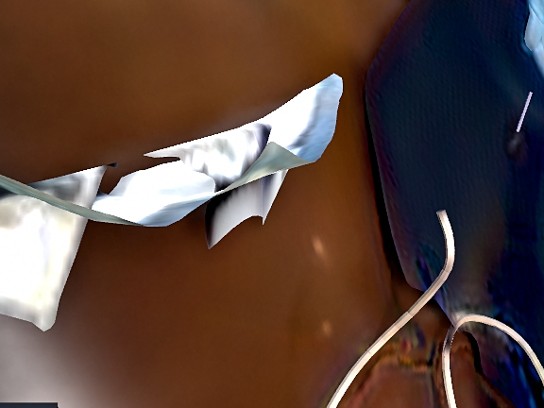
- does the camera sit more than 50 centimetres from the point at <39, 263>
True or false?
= False.
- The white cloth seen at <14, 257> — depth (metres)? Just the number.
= 0.233
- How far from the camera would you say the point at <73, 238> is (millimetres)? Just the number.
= 246
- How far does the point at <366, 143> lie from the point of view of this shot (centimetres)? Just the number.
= 40.0
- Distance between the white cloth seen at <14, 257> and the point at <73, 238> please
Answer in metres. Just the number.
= 0.021
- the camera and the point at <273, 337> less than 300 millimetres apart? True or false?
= False.
